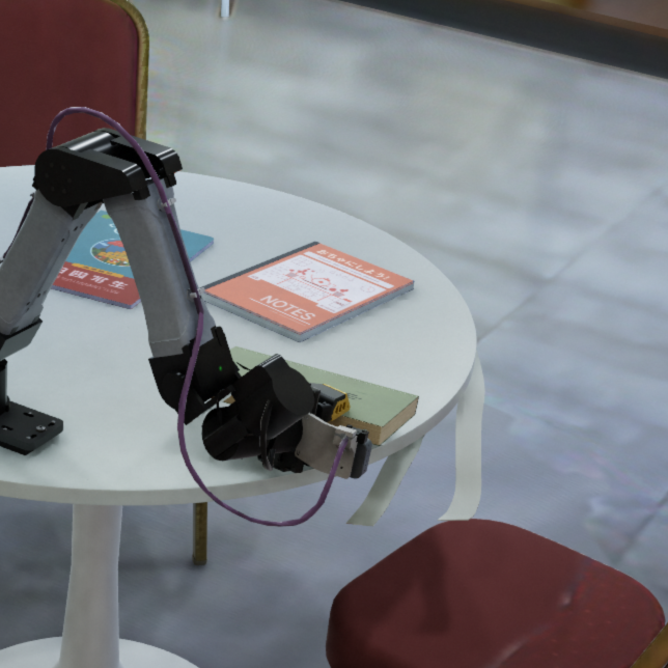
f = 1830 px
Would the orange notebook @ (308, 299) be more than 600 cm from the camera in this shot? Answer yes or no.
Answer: no
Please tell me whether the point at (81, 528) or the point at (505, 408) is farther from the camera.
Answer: That's the point at (505, 408).
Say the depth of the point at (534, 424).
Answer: Roughly 387 cm from the viewpoint.
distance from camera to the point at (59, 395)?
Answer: 223 cm or so.
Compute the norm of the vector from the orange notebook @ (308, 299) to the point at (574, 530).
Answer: It's about 118 cm.
